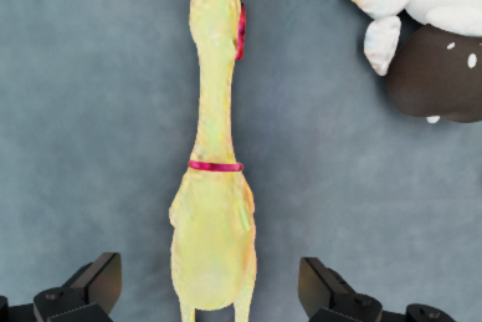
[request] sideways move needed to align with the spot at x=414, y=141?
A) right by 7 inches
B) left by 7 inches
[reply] A)
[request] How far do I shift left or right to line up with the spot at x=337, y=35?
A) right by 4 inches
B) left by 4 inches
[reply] A)
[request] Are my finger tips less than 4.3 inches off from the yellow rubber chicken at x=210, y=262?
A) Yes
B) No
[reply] A)
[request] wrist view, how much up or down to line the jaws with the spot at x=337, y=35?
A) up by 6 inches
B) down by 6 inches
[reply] A)
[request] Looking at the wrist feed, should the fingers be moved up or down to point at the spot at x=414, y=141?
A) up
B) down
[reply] A)
